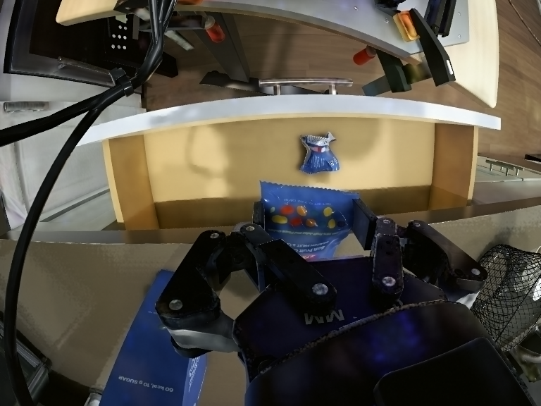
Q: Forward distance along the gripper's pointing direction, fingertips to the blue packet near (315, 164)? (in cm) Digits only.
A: 19.8
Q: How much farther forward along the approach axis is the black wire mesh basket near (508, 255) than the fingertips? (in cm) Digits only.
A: 2.0
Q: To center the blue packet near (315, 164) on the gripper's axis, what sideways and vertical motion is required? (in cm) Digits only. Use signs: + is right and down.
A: (+5.0, +1.6)
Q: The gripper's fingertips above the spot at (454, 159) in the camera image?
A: no
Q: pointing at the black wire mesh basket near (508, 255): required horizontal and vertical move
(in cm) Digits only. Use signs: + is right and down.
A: (+37.4, +10.5)
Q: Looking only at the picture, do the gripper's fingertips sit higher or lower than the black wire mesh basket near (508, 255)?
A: higher
